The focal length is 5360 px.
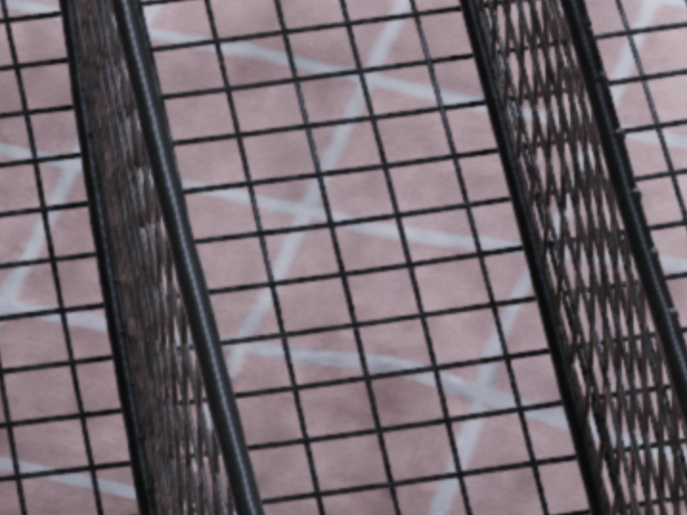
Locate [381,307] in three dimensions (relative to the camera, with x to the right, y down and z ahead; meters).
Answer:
(0.007, 0.009, 1.010)

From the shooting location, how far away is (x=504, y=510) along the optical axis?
0.974 meters

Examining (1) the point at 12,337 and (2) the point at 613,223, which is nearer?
(2) the point at 613,223

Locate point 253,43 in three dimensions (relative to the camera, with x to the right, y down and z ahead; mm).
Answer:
(-18, -42, 1063)

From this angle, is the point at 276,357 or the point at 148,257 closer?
the point at 148,257

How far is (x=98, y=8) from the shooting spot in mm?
831

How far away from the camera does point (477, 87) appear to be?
1.053 meters

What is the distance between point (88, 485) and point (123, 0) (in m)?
0.213

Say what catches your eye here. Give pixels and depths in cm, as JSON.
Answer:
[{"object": "black wire container", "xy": [94, 69], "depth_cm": 89.5}]

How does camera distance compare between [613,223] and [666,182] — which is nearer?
[613,223]

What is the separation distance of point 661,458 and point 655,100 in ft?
0.745

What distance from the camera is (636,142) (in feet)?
3.420

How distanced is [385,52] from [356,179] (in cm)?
3.6

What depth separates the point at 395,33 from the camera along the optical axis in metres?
1.065

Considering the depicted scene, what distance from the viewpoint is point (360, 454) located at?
3.229ft

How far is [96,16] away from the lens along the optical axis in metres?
0.849

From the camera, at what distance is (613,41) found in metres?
1.063

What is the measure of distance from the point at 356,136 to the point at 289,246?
3.2 centimetres
